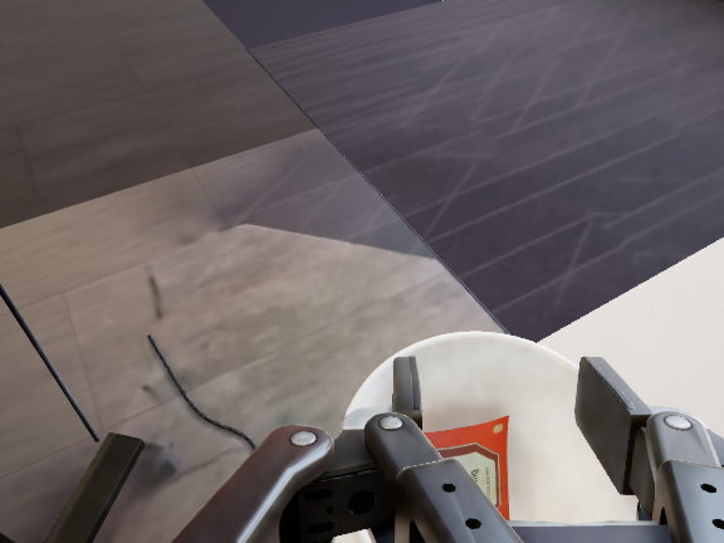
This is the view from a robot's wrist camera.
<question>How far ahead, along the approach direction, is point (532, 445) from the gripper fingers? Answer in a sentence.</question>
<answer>Depth-wise, along the approach, point (532, 445) lies in front of the fingers by 34 mm.</answer>
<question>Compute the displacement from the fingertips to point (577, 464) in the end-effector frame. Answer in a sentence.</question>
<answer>In the end effector's own frame, reaching point (577, 464) takes a move of 33 mm right, 38 mm down and 14 mm forward.</answer>
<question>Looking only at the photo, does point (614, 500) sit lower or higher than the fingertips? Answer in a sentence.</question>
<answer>Point (614, 500) is lower in the photo.</answer>
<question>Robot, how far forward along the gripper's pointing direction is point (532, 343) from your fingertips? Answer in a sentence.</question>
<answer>In the pointing direction, the distance still to close between the jaws and point (532, 343) is 19 mm.</answer>
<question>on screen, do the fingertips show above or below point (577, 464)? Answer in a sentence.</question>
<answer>In the photo, the fingertips are above point (577, 464).</answer>
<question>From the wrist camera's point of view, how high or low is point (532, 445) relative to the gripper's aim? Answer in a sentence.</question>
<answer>From the hand camera's perspective, point (532, 445) is offset from the gripper centerline by 43 mm down.</answer>
